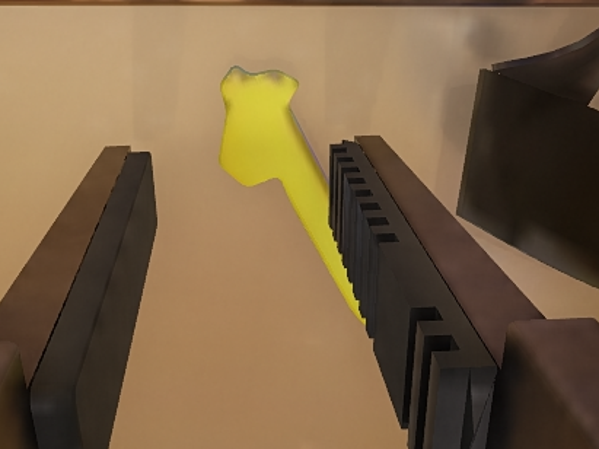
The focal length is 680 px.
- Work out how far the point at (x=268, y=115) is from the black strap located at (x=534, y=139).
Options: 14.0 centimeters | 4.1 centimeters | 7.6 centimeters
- 4.1 centimeters
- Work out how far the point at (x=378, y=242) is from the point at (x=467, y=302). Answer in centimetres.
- 1.4 centimeters.
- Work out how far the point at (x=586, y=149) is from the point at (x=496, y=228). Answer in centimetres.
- 2.1 centimeters.
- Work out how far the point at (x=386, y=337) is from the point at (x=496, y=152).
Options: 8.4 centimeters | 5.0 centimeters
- 5.0 centimeters
